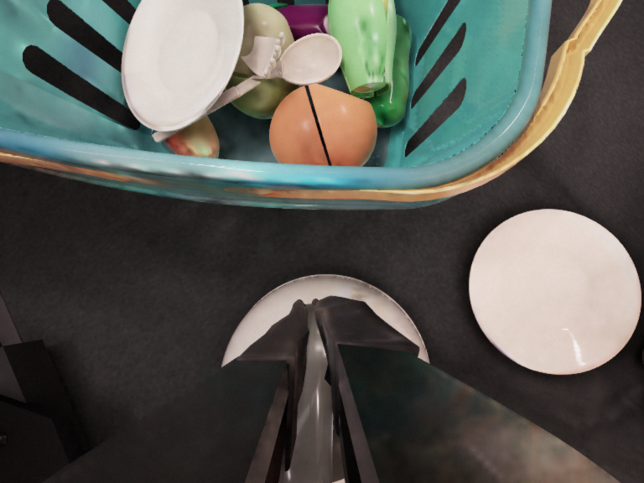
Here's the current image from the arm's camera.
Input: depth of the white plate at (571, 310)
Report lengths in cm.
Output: 22.2 cm
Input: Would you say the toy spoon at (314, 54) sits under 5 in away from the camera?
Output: no
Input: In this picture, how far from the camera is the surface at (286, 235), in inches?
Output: 9.6 in
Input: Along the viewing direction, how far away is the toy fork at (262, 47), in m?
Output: 0.199 m
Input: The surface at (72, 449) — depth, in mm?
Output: 194 mm
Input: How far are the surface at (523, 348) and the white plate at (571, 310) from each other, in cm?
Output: 3.9 cm
